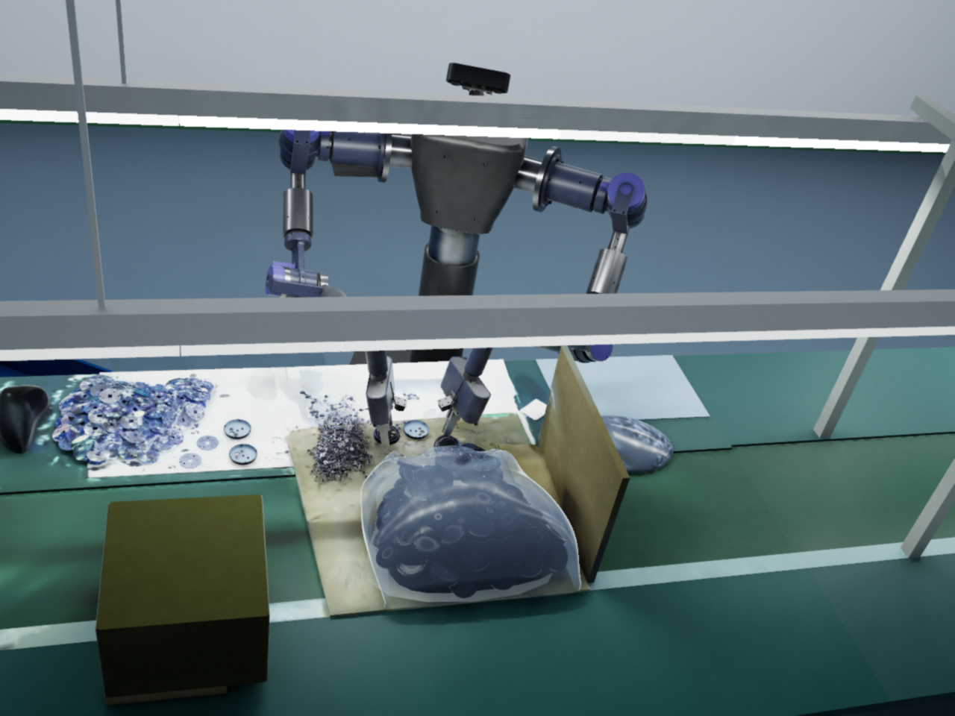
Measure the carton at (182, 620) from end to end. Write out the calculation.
Real size ≈ 35.3 cm
Endpoints: (175, 499), (186, 689)
Apparent size = √((186 − 175)² + (689 − 499)²) = 190 px
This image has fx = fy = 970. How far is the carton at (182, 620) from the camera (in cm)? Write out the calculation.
Distance = focal length × real size ÷ apparent size = 970 × 35.3 ÷ 190 = 180.2 cm
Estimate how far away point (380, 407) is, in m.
2.221
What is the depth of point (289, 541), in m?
2.153
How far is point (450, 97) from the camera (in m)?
1.979
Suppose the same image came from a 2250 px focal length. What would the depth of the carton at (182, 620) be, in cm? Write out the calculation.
Distance = focal length × real size ÷ apparent size = 2250 × 35.3 ÷ 190 = 418.0 cm
